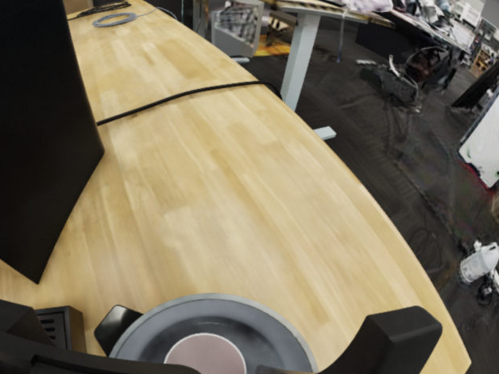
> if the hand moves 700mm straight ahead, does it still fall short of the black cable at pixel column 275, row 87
no
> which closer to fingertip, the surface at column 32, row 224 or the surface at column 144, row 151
Of the surface at column 32, row 224 and the surface at column 144, row 151, the one closer to the gripper's fingertips is the surface at column 32, row 224.
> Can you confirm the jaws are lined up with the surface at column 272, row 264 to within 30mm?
no
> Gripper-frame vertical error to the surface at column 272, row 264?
In the tool frame, the vertical correction needed to align with the surface at column 272, row 264 is 26mm up.
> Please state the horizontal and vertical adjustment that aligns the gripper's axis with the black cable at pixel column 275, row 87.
Aligning the claw with the black cable at pixel column 275, row 87 in the gripper's frame takes 121mm right and 234mm up.
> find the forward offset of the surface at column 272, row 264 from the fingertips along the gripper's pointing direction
Projected onto the approach axis, the distance from the fingertips to the surface at column 272, row 264 comes to 97mm.
